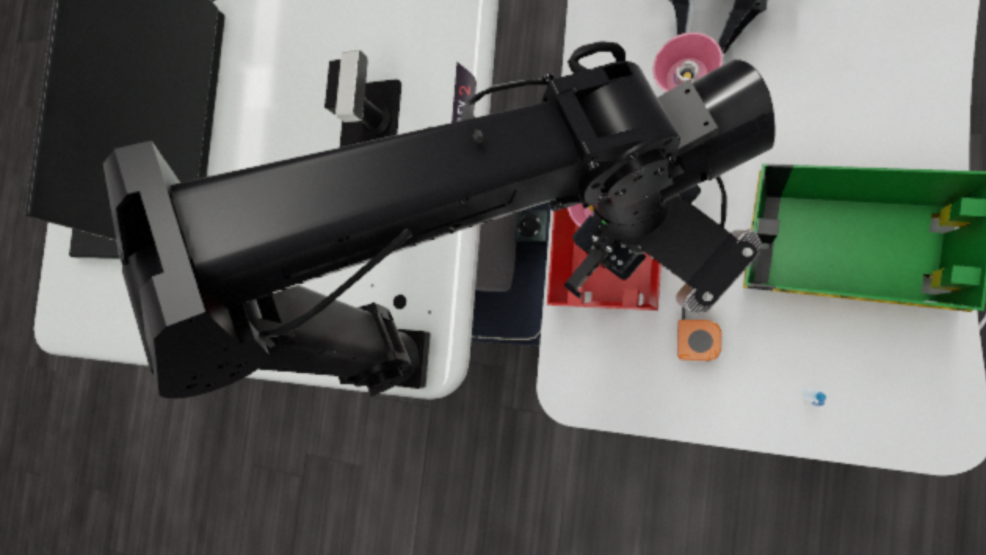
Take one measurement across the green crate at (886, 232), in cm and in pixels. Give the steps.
True size ≈ 13.2 cm
Opposite edges: (865, 297), (879, 167)
Apparent size = √((879 - 865)² + (297 - 167)²) = 131 px
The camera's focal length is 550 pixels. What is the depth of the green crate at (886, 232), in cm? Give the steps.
Depth = focal length × true size / apparent size = 550 × 13.2 / 131 = 55.4 cm
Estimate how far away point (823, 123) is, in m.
0.613
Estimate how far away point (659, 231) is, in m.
0.433
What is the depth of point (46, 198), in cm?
55.7
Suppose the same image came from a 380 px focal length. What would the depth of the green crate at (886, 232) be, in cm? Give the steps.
Depth = focal length × true size / apparent size = 380 × 13.2 / 131 = 38.3 cm
